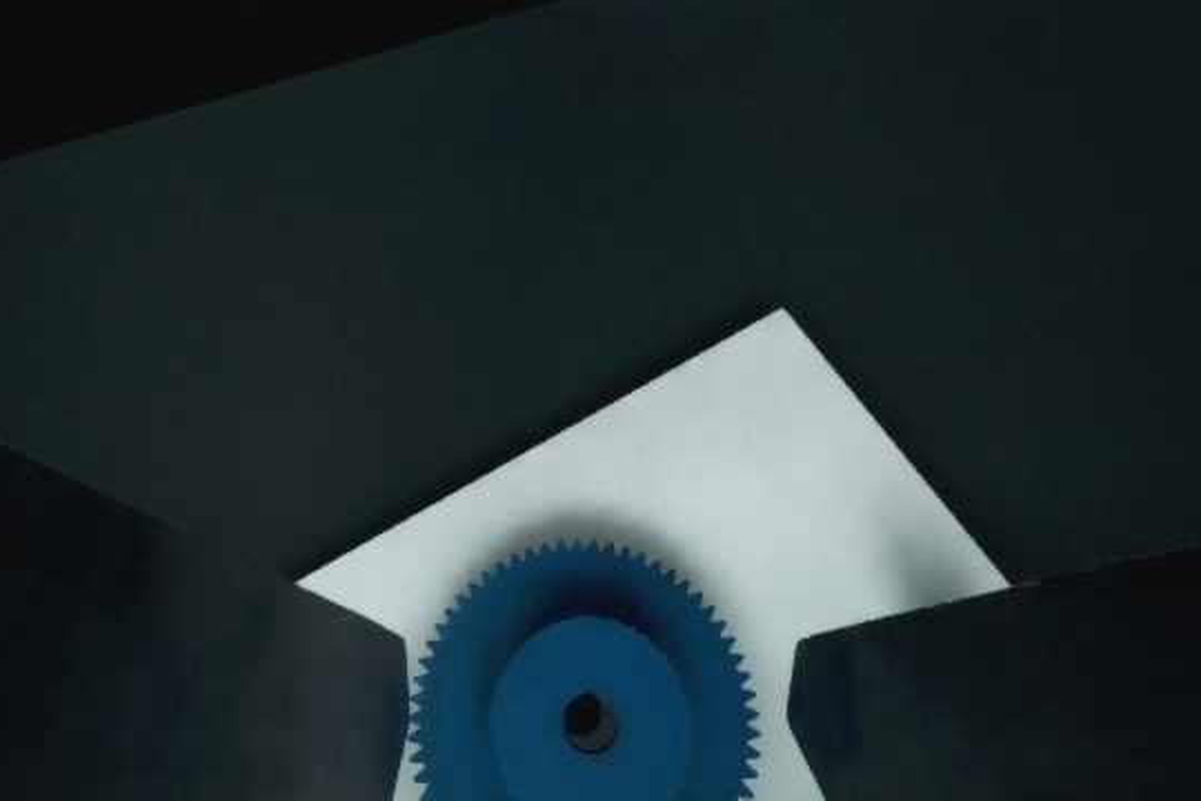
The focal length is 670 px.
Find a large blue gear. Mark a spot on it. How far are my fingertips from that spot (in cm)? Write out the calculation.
Where the fingertips would meet: at (599, 674), depth ≈ 8.0 cm
Large blue gear: at (681, 655), depth ≈ 12.2 cm
Forward = object depth - fingertip depth = 12.2 - 8.0 = 4.2 cm
Right of the fingertips ≈ 2.0 cm
Down from the fingertips ≈ 1.4 cm
Total distance = sqrt(forward^2 + right^2 + down^2) = sqrt(4.2^2 + 2.0^2 + 1.4^2) = 4.9 cm
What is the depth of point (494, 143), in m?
0.18
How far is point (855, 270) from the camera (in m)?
0.17
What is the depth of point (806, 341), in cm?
15.7
